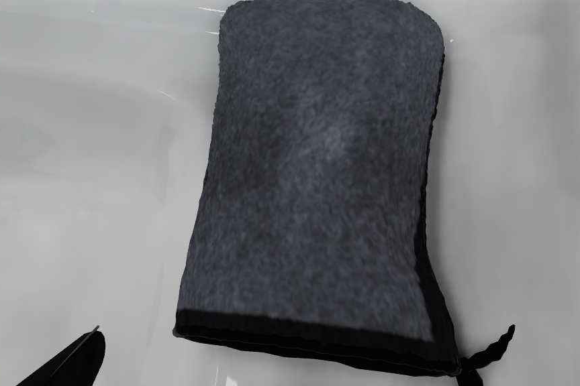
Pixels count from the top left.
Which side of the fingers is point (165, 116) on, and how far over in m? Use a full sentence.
The sideways correction needed to align the end effector with point (165, 116) is 0.091 m left.
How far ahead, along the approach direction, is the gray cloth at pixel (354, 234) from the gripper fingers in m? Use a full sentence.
The gripper's remaining advance to be level with the gray cloth is 0.042 m.
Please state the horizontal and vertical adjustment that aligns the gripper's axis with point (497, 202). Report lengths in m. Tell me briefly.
Move 0.056 m right and 0.011 m down.
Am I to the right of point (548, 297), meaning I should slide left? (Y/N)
N
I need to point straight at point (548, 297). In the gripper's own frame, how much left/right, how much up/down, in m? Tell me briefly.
Go 0.062 m right and 0.027 m down.
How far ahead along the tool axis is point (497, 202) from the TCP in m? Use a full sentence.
Along the tool axis, point (497, 202) sits beyond the tool tip by 0.069 m.
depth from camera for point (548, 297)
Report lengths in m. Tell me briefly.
The picture puts point (548, 297) at a depth of 0.137 m.
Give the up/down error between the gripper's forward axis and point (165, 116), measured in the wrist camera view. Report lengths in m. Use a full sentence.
In the end effector frame, the vertical misalignment between the approach axis and point (165, 116) is 0.003 m up.
